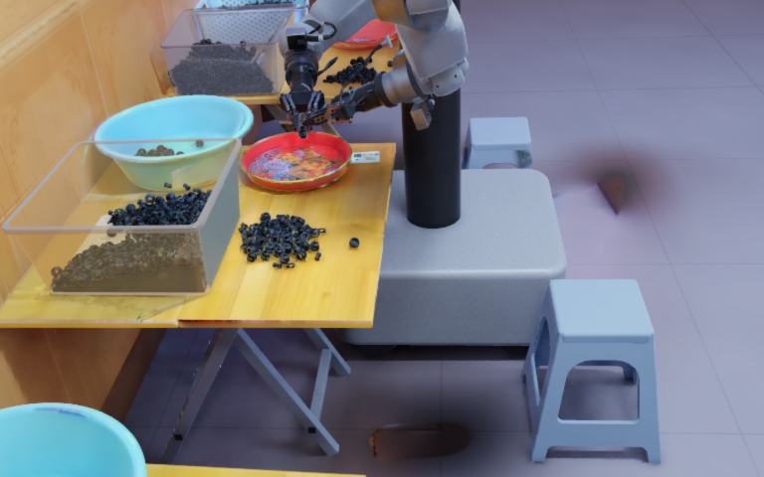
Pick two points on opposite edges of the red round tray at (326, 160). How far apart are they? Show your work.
Real size ≈ 21.7 cm
Edges: (239, 160), (349, 160)
Size in the image = 349 - 239 = 110 px
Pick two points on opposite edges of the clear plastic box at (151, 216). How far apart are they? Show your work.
Real size ≈ 36.6 cm
Edges: (9, 216), (239, 216)
Size in the image = 239 - 9 = 230 px
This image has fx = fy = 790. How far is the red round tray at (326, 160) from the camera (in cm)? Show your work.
Distance from the camera = focal length * real size / size in the image = 790 * 21.7 / 110 = 155.8 cm
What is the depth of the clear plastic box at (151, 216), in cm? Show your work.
Distance from the camera = focal length * real size / size in the image = 790 * 36.6 / 230 = 125.7 cm
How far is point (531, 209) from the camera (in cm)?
187.0
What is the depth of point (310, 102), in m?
1.61
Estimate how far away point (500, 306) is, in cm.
170.9
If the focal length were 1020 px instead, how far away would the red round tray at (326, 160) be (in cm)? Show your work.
Distance from the camera = focal length * real size / size in the image = 1020 * 21.7 / 110 = 201.2 cm
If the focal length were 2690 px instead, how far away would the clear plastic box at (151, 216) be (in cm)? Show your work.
Distance from the camera = focal length * real size / size in the image = 2690 * 36.6 / 230 = 428.1 cm
